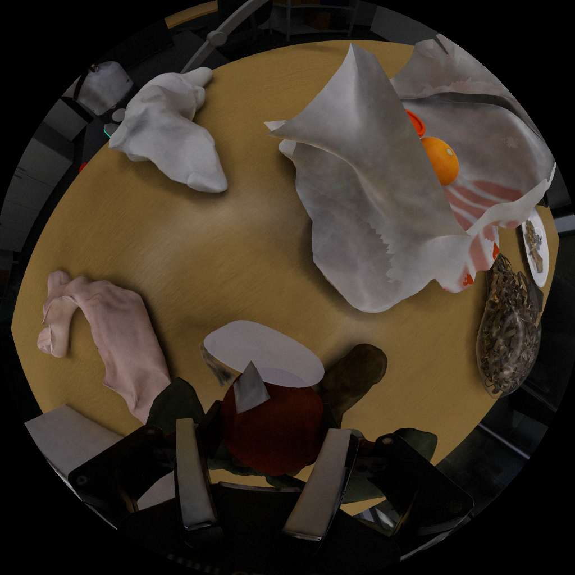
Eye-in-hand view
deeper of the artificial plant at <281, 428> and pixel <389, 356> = pixel <389, 356>
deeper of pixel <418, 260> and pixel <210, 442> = pixel <418, 260>
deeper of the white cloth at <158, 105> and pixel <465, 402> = pixel <465, 402>
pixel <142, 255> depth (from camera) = 21 cm
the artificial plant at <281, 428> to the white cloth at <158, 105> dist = 33 cm
